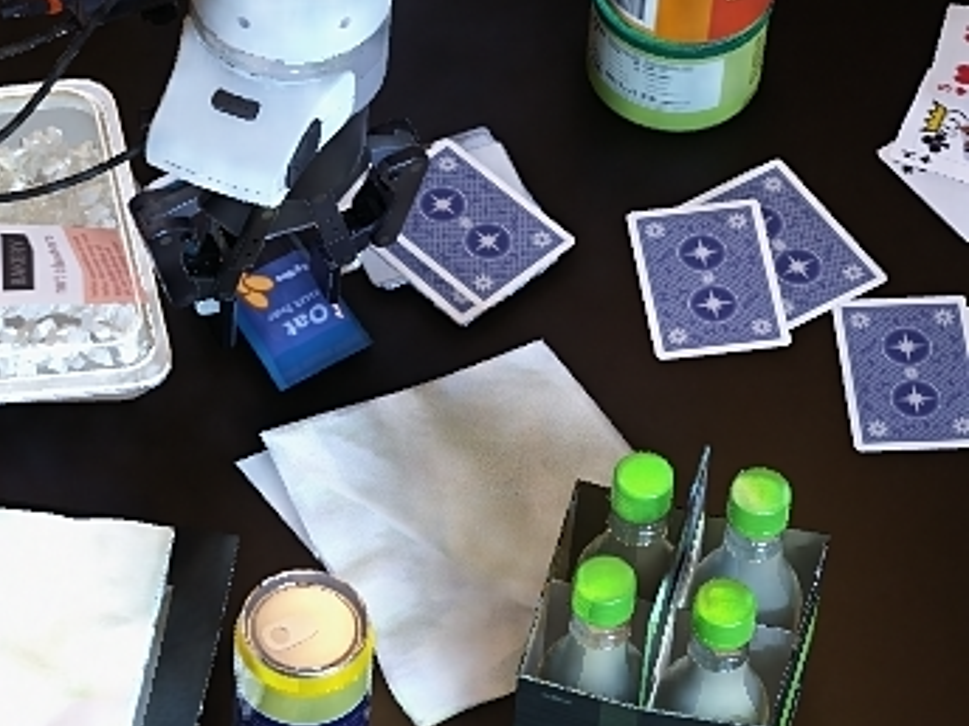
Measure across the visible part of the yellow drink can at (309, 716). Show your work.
Real size ≈ 5.7 cm
Edge pixels: (234, 714), (368, 718)
Size in the image = √((368 - 234)² + (718 - 714)²) = 134 px
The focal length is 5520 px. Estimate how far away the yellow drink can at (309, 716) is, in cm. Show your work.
Depth = focal length · real size / size in the image = 5520 · 5.7 / 134 = 234.8 cm
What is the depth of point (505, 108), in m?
2.666
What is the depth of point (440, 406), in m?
2.545
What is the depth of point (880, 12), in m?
2.702
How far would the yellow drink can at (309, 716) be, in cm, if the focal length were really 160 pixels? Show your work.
Depth = focal length · real size / size in the image = 160 · 5.7 / 134 = 6.8 cm
